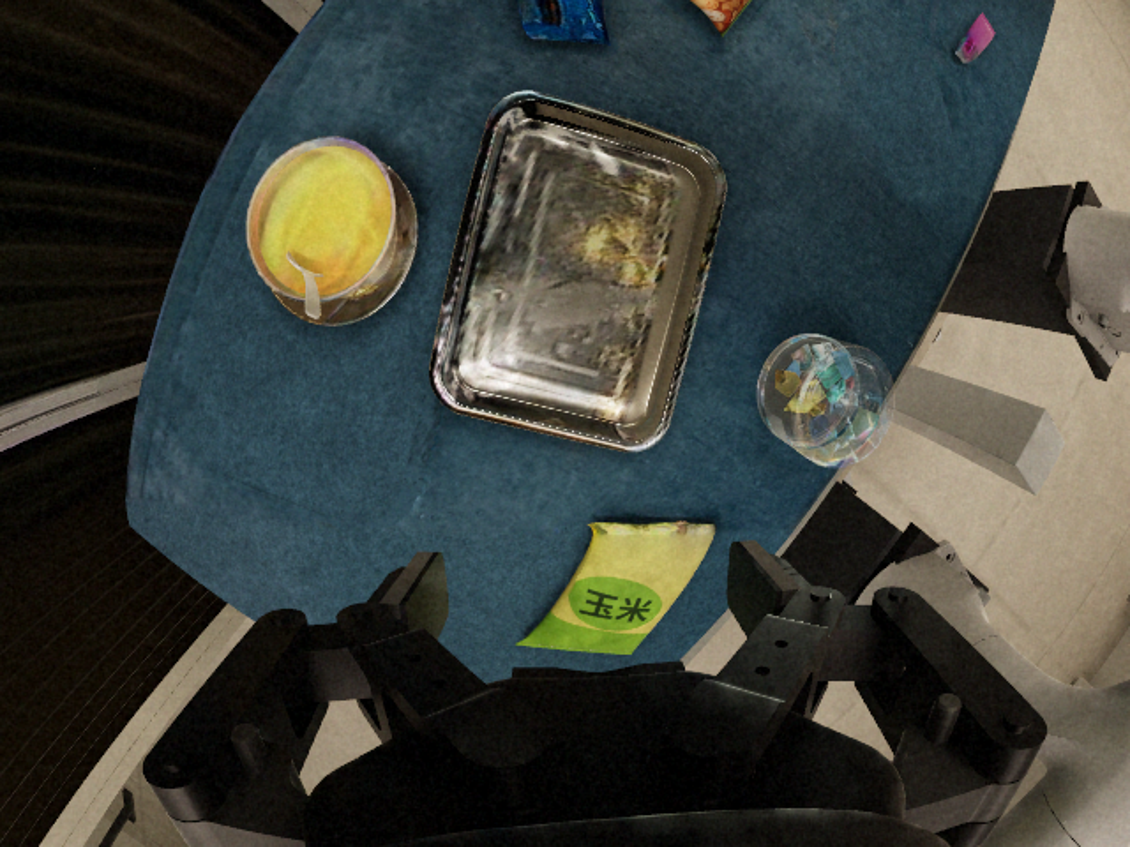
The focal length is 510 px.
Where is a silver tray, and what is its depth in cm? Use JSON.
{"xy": [611, 216], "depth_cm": 37.1}
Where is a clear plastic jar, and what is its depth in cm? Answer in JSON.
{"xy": [850, 415], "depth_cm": 35.2}
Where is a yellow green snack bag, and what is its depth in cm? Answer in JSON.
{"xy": [622, 602], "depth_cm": 42.7}
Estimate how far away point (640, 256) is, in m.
0.38
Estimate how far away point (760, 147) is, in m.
0.36
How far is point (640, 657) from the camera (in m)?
0.49
